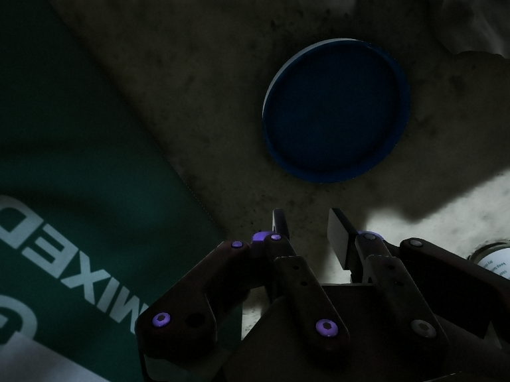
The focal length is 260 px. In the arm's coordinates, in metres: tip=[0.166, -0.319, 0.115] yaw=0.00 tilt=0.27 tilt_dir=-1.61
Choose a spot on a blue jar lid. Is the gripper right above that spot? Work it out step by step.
Blue jar lid: pixel (329, 138)
Going straight down, the gripper lands at: (295, 177)
Error right in the picture ~ 0.022 m
Error up in the picture ~ 0.035 m
Picture right, in the arm's axes = (cos(yaw), sin(yaw)) = (cos(0.00), sin(0.00)) = (1.000, 0.000)
Picture up, in the arm's axes = (-sin(yaw), cos(yaw)) = (0.000, 1.000)
Move = error right * picture right + error up * picture up = 0.022 * (1.000, 0.000) + 0.035 * (0.000, 1.000) = (0.022, 0.035) m
Goal = tip + move = (0.166, -0.319) + (0.022, 0.035) = (0.188, -0.284) m
Length of the move = sqrt(0.022**2 + 0.035**2) = 0.041 m
Lined up (within 0.02 m)? 0.041 >= 0.02, so no
